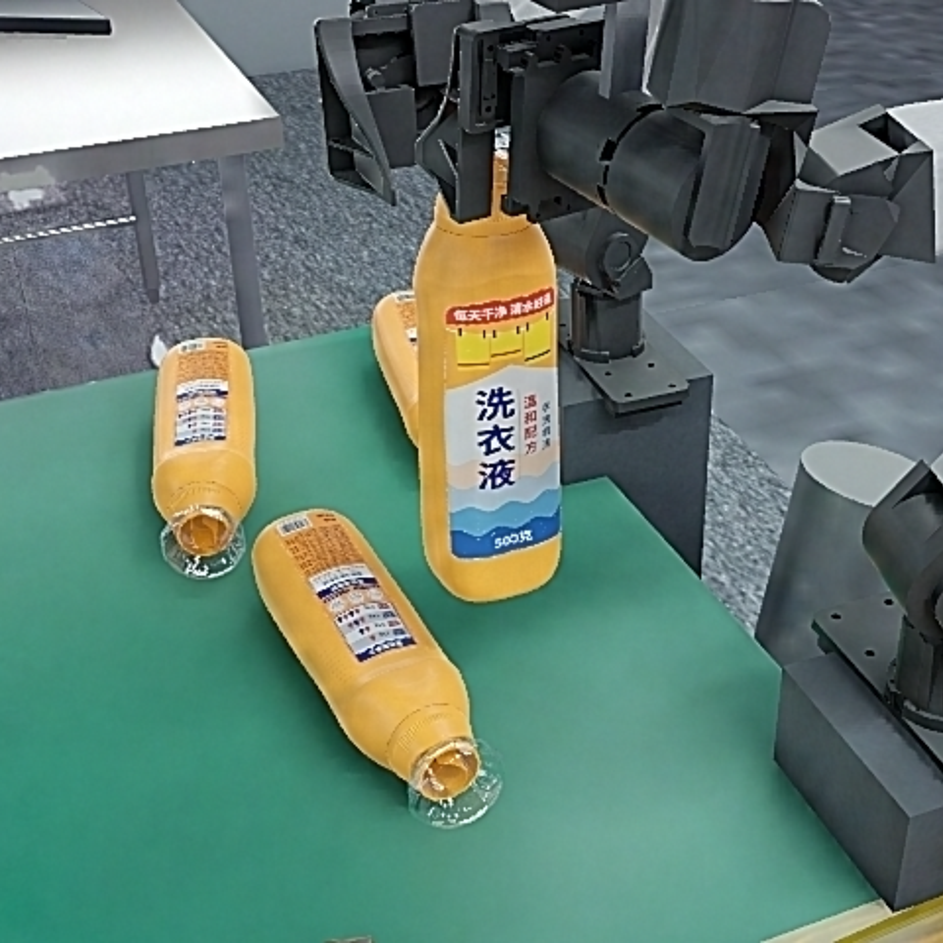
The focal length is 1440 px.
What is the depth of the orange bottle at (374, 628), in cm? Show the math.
Real span: about 8.5 cm
Opposite edges: (309, 673), (410, 604)
Apparent span = sqrt((410 - 309)^2 + (673 - 604)^2) = 122 px
Distance = focal length * real span / apparent span = 1440 * 8.5 / 122 = 100.3 cm
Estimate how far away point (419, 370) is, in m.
0.857
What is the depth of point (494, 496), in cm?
87.2
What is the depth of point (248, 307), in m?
2.178
